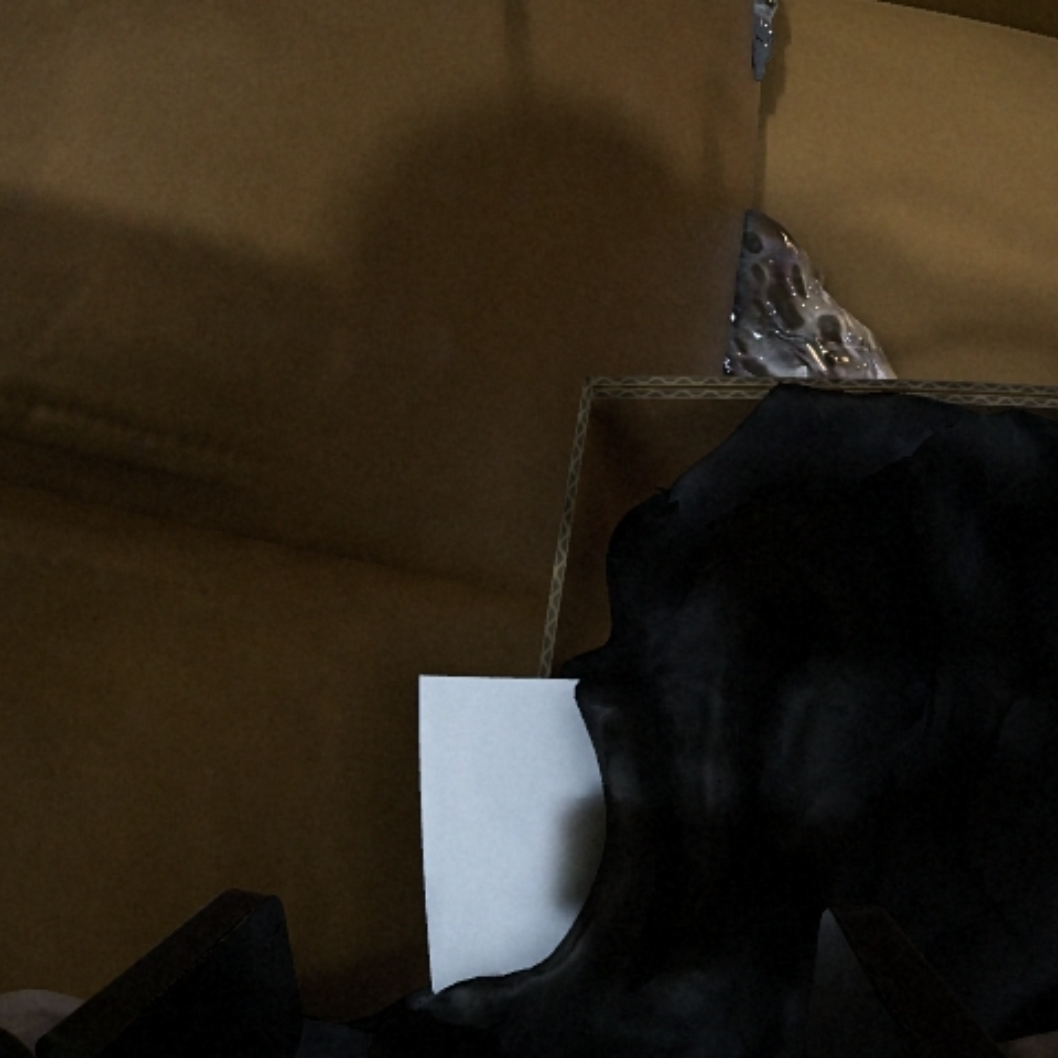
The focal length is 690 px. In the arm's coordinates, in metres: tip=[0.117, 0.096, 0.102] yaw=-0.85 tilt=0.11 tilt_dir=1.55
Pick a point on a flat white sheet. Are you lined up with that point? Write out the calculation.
Flat white sheet: at (547, 825)
Where the gripper would land: (606, 796)
Offset right in the picture ≈ -0.013 m
Offset up in the picture ≈ -0.006 m
Picture right, in the arm's axes = (cos(yaw), sin(yaw)) = (cos(-0.85), sin(-0.85)) = (0.660, -0.751)
Picture up, in the arm's axes = (-sin(yaw), cos(yaw)) = (0.751, 0.660)
Move = offset right * picture right + offset up * picture up = -0.013 * (0.660, -0.751) + (-0.006) * (0.751, 0.660) = (-0.013, 0.006) m
Goal = tip + move = (0.117, 0.096) + (-0.013, 0.006) = (0.104, 0.102) m
Distance to move = sqrt((-0.013)^2 + 0.006^2) = 0.014 m
Lined up (within 0.02 m)? 0.014 < 0.02, so yes
